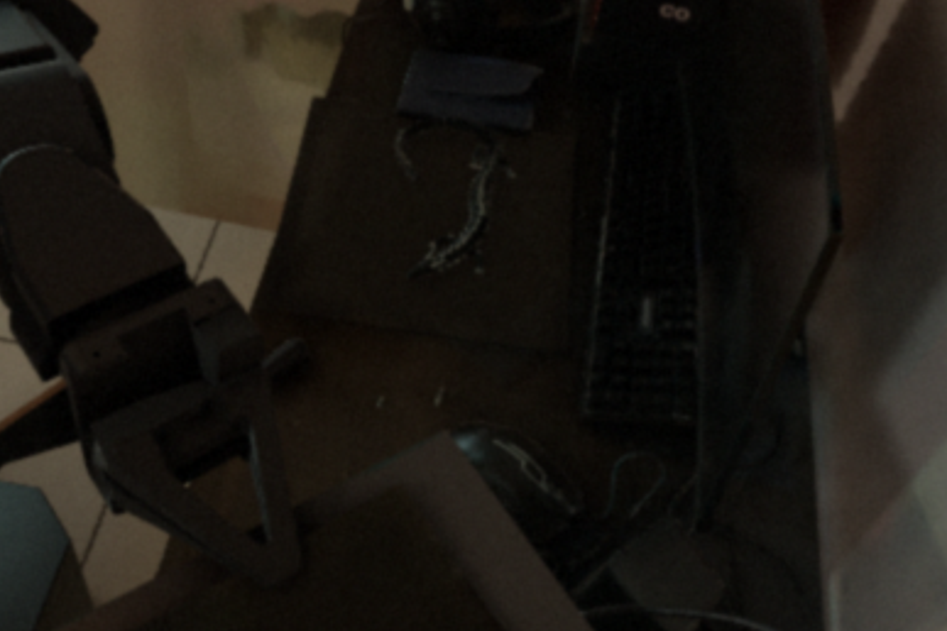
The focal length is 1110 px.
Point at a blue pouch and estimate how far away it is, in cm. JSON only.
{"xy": [478, 91], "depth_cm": 117.0}
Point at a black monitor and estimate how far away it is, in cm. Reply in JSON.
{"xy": [764, 74], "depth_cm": 78.4}
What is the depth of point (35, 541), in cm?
134.2
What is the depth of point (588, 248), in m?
1.090
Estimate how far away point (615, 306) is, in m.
1.027
